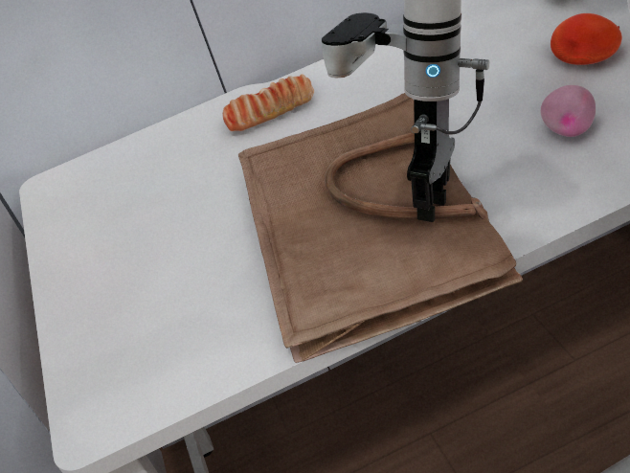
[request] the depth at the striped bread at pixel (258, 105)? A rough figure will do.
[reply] About 118 cm from the camera.
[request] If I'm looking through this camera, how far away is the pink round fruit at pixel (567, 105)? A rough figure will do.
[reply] The camera is 97 cm from the pink round fruit at pixel (567, 105).
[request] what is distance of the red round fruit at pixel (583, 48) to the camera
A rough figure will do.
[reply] The red round fruit at pixel (583, 48) sits about 108 cm away.
